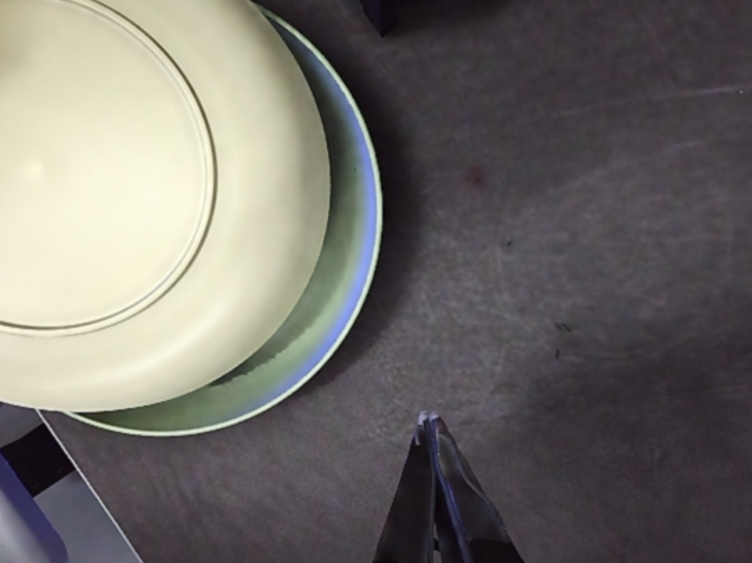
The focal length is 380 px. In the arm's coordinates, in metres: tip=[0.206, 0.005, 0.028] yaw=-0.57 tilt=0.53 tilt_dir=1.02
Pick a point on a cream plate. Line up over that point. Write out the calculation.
Cream plate: pixel (100, 187)
Spot straight below the gripper: (414, 353)
Error right in the picture ≈ -0.113 m
Error up in the picture ≈ 0.072 m
Picture right, in the arm's axes = (cos(yaw), sin(yaw)) = (cos(-0.57), sin(-0.57)) = (0.842, -0.540)
Picture up, in the arm's axes = (-sin(yaw), cos(yaw)) = (0.540, 0.842)
Move = error right * picture right + error up * picture up = -0.113 * (0.842, -0.540) + 0.072 * (0.540, 0.842) = (-0.056, 0.122) m
Goal = tip + move = (0.206, 0.005) + (-0.056, 0.122) = (0.150, 0.127) m
Length of the move = sqrt((-0.056)^2 + 0.122^2) = 0.134 m
Lined up before the move (within 0.02 m)? 0.134 >= 0.02, so no
